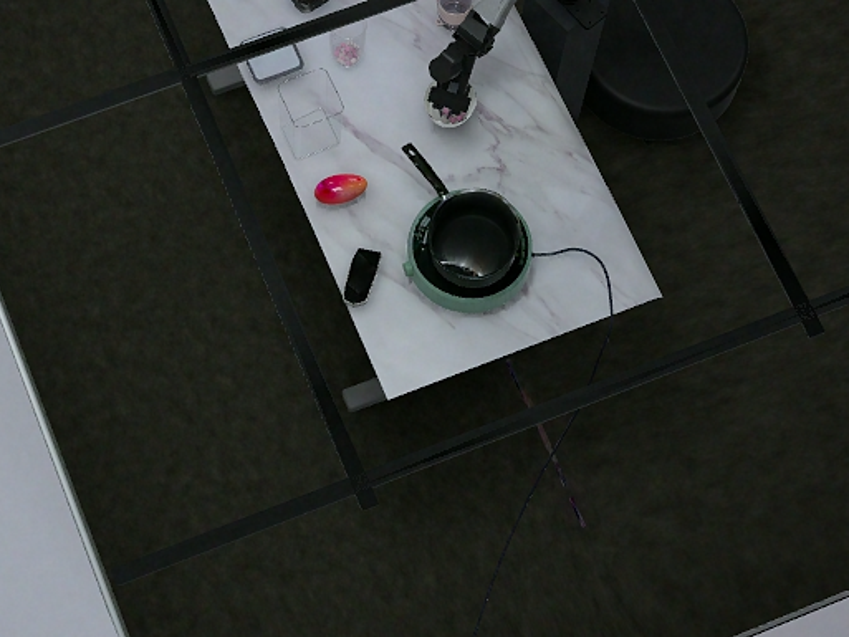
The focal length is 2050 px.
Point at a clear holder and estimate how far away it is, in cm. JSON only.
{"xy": [308, 124], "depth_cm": 447.6}
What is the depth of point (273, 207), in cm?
537.1
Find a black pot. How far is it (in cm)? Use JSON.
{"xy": [465, 222], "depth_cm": 451.0}
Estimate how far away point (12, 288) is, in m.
5.286
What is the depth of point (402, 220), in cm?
458.7
